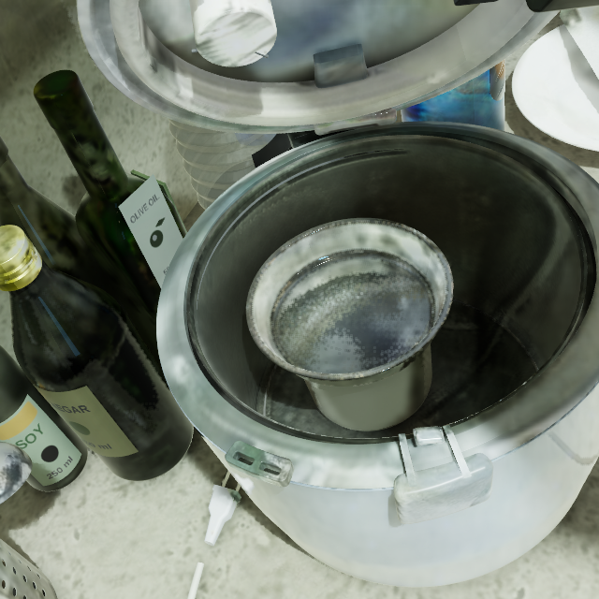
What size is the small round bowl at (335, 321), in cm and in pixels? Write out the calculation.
True size ≈ 13.4 cm
Edge pixels: (246, 302), (451, 302)
Size in pixels = 451 - 246 = 205 px
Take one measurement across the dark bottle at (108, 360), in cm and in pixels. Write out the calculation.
True size ≈ 8.0 cm
Edge pixels: (54, 408), (139, 335)
Size in pixels = sqrt((139 - 54)^2 + (408 - 335)^2) = 112 px
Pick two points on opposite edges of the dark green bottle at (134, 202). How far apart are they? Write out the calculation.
True size ≈ 7.4 cm
Edge pixels: (80, 236), (165, 184)
Size in pixels = sqrt((165 - 80)^2 + (236 - 184)^2) = 100 px
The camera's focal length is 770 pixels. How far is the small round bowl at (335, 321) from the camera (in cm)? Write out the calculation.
Depth = focal length * true size / size in pixels = 770 * 13.4 / 205 = 50.3 cm
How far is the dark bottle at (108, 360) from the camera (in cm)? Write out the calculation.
Depth = focal length * true size / size in pixels = 770 * 8.0 / 112 = 55.0 cm
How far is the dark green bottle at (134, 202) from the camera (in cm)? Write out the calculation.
Depth = focal length * true size / size in pixels = 770 * 7.4 / 100 = 57.0 cm
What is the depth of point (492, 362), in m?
0.564
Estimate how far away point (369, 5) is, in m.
0.439
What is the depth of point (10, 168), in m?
0.515
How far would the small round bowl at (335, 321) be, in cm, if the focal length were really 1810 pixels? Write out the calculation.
Depth = focal length * true size / size in pixels = 1810 * 13.4 / 205 = 118.3 cm
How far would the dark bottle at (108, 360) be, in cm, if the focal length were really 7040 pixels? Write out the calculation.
Depth = focal length * true size / size in pixels = 7040 * 8.0 / 112 = 502.9 cm
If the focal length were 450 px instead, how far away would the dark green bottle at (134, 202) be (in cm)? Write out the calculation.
Depth = focal length * true size / size in pixels = 450 * 7.4 / 100 = 33.3 cm
